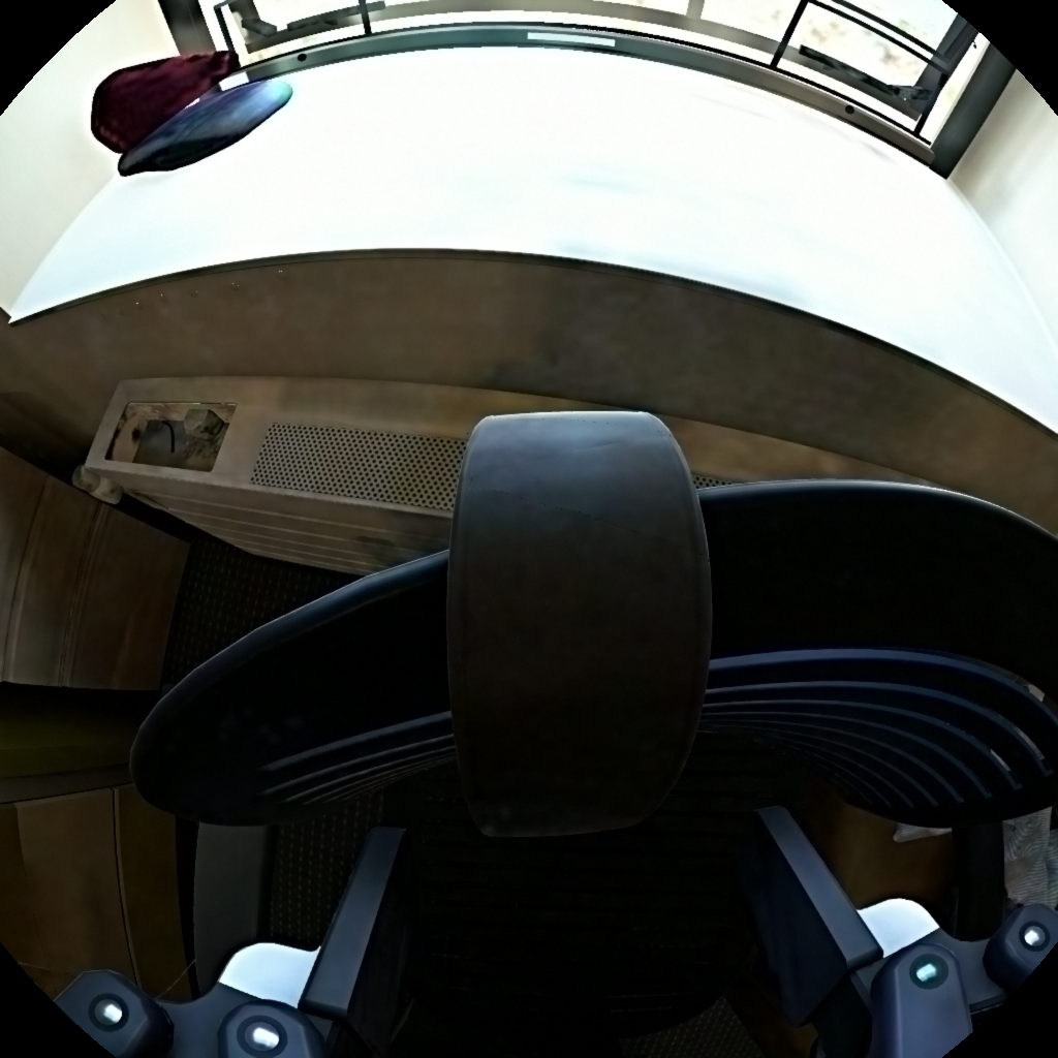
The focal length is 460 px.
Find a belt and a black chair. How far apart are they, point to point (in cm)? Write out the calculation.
Belt: at (571, 629), depth ~ 6.0 cm
Black chair: at (203, 751), depth ~ 7.4 cm
Offset across the image ~ 8.3 cm
Depth offset = 7.4 - 6.0 = 1.4 cm
Total distance = sqrt(offset across the image**2 + depth offset**2) = sqrt(8.3**2 + 1.4**2) = 8.4 cm
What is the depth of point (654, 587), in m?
0.060
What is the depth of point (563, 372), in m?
0.352
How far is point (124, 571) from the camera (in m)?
0.689
